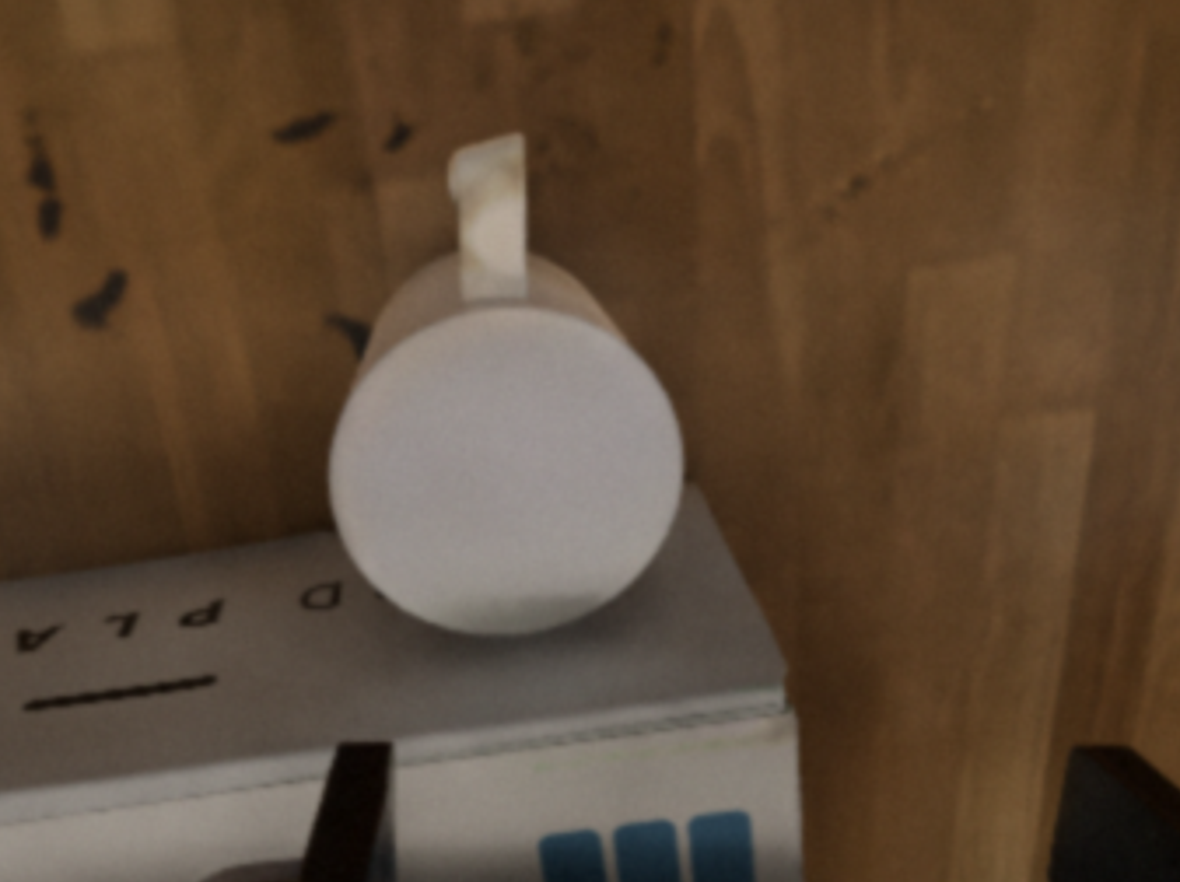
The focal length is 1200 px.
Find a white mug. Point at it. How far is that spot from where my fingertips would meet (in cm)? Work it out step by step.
Where the fingertips would meet: at (706, 765), depth ≈ 16.9 cm
White mug: at (547, 442), depth ≈ 24.2 cm
Ahead = object depth - fingertip depth = 24.2 - 16.9 = 7.3 cm
Right of the fingertips ≈ -1.7 cm
Down from the fingertips ≈ -5.6 cm
Straight-line distance = √(ahead² + right² + down²) = √(7.3² + (-1.7)² + (-5.6)²) = 9.4 cm
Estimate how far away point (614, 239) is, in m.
0.30
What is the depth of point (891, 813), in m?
0.39
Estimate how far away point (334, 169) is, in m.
0.29
